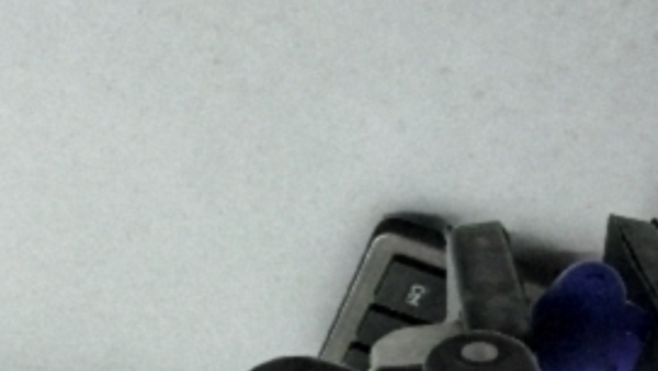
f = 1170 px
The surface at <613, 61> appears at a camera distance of 0.270 metres.
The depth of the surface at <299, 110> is 0.290 metres.
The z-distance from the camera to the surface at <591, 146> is 0.289 metres.
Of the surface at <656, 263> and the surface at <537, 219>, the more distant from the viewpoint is the surface at <537, 219>.
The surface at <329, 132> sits 0.295 metres from the camera.
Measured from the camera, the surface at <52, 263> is 0.341 metres away.
